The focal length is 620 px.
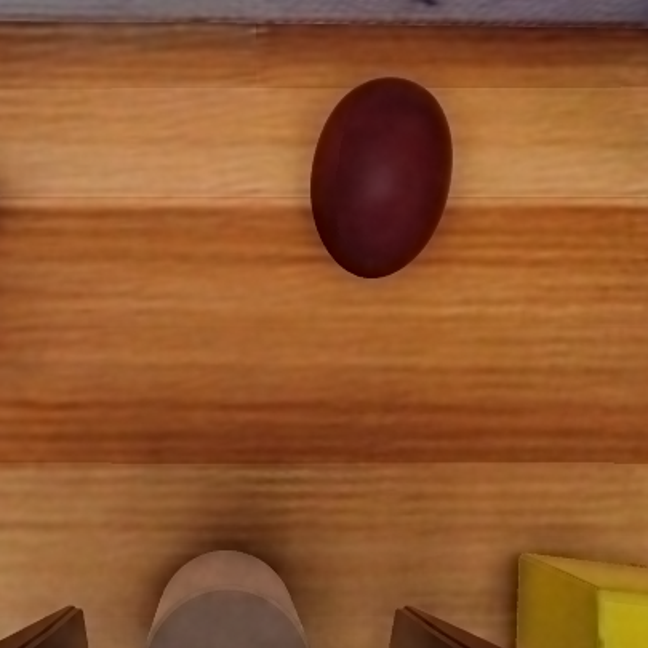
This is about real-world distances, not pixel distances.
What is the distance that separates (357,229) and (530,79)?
64 millimetres

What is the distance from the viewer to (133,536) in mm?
129

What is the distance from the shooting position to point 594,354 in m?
0.15

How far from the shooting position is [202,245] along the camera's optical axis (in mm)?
141

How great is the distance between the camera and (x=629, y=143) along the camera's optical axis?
0.16 m

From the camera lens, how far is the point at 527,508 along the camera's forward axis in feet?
0.47

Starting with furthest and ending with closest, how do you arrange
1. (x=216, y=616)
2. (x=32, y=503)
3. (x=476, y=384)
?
(x=476, y=384)
(x=32, y=503)
(x=216, y=616)

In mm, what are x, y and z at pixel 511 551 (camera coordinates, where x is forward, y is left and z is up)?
(143, -39, -49)

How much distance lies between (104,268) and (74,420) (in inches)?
1.38

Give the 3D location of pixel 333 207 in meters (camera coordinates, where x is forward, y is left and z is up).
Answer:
(0.139, -0.001, 0.026)

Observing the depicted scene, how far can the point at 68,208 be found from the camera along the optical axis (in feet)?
0.45

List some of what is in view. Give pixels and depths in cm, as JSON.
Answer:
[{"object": "dark red egg", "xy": [376, 135], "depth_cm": 13.6}]

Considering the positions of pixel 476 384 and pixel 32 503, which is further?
pixel 476 384

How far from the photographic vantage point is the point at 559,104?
0.16 metres

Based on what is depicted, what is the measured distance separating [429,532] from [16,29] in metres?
0.15

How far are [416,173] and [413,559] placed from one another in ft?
0.27

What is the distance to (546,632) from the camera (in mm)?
128

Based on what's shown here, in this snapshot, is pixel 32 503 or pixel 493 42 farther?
pixel 493 42
